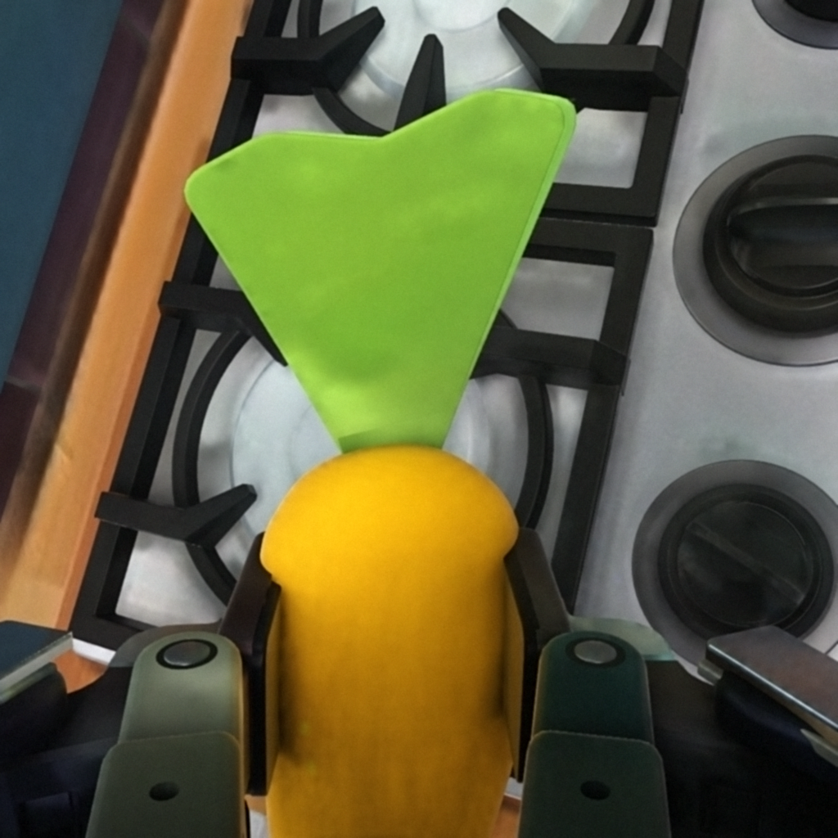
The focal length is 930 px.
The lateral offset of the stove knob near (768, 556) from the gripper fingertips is 8.0 cm right.
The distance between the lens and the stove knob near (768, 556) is 20.3 cm.
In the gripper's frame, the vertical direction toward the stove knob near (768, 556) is down.
